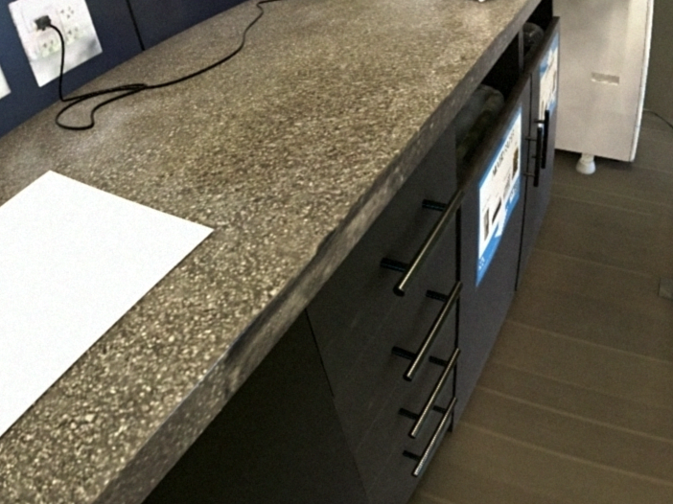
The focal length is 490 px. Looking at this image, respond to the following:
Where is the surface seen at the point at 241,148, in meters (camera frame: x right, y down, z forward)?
(-0.088, -0.094, 0.436)

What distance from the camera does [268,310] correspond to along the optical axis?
287mm

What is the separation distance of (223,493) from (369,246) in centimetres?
23.4

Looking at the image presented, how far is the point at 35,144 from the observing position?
0.563 m

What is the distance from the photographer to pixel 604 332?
3.863 ft

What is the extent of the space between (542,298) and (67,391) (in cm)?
130.1

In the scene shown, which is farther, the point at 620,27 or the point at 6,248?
the point at 620,27

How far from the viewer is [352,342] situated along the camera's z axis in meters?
0.439

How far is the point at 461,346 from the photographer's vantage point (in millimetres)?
847

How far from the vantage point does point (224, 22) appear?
85.9cm

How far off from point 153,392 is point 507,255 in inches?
36.78

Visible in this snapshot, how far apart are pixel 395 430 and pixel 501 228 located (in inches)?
17.44

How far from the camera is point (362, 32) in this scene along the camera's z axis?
2.140 feet

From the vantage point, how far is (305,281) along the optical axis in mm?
314

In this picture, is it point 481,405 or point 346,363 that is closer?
point 346,363

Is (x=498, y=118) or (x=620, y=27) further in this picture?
(x=620, y=27)

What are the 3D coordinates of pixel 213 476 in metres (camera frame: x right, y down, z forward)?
(-0.083, 0.156, 0.304)
